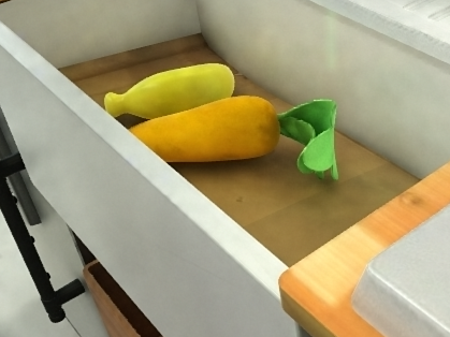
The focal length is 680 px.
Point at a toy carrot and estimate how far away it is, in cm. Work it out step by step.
Pixel: (228, 123)
Edges: (232, 159), (236, 96)
Apparent span = √((236 - 232)² + (159 - 96)²) = 63 px
Real span ≈ 3.7 cm
Distance from the camera = focal length · real span / apparent span = 680 · 3.7 / 63 = 39.9 cm
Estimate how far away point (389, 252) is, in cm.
20.9
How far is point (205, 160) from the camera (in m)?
0.401
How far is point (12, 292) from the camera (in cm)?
100.0
